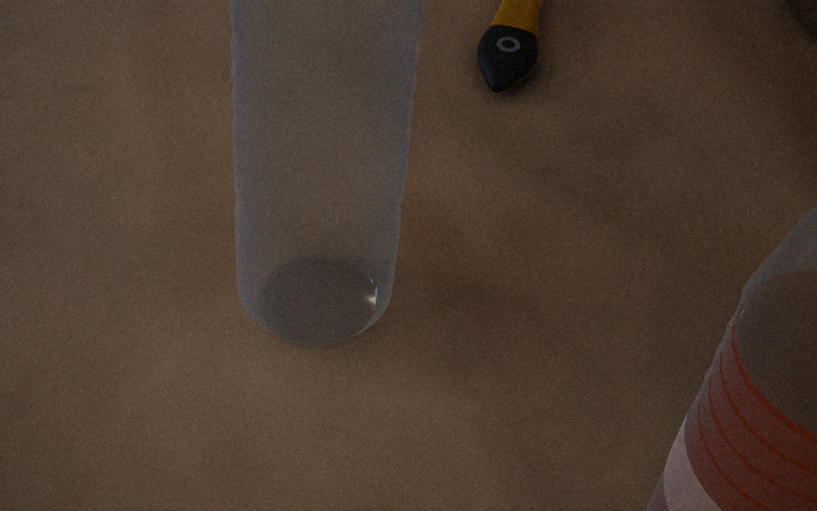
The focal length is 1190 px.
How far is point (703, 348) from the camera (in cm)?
42.9
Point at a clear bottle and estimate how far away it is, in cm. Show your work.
Position in the image: (352, 127)
Opposite edges: (233, 172), (406, 172)
Span in the image = 406 − 233 = 173 px
Real span ≈ 5.3 cm
Distance from the camera = focal length × real span ÷ span in the image = 1190 × 5.3 ÷ 173 = 36.5 cm
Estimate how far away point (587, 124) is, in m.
0.508
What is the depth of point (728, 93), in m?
0.531
